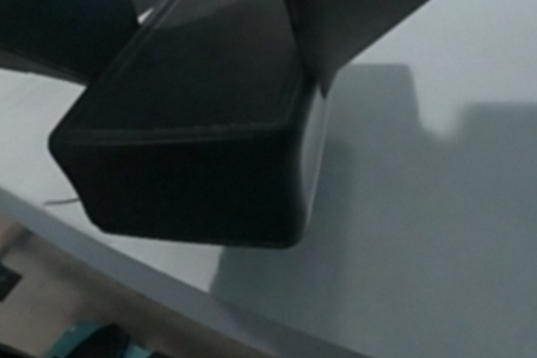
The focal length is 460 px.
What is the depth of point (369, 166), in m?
0.15
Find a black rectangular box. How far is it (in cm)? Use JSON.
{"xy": [139, 158], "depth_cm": 7.9}
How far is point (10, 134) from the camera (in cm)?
22.0
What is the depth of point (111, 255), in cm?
15.1
